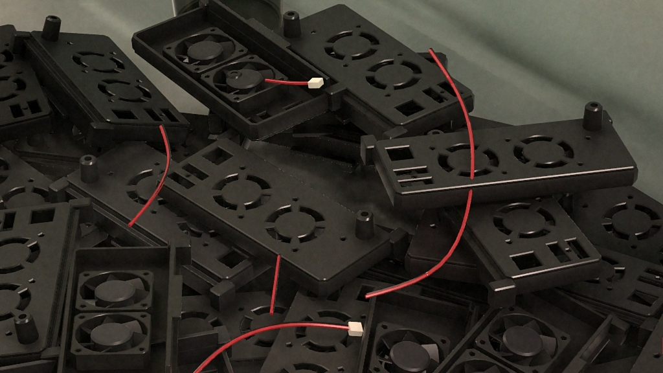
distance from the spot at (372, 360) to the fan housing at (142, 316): 0.12 metres
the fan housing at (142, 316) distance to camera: 1.20 metres
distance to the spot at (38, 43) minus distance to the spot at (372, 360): 0.24 metres
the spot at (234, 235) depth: 1.28 metres
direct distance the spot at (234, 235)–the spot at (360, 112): 0.11 metres
